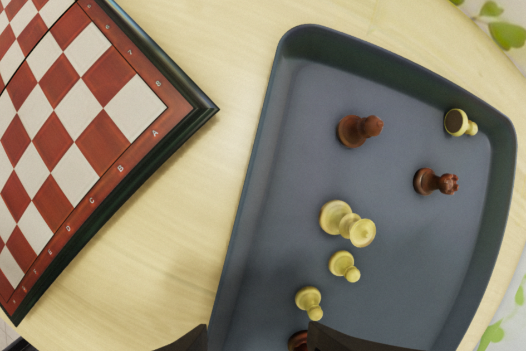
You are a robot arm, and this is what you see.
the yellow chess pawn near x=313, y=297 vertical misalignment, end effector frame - 2.2 cm down
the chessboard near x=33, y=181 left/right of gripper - left
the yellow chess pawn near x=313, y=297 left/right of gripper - right
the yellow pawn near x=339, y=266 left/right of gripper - right
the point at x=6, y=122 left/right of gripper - left
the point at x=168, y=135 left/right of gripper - left
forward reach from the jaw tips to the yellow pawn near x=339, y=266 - 7.0 cm
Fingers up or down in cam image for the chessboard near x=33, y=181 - up
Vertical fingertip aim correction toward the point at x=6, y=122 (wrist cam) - up
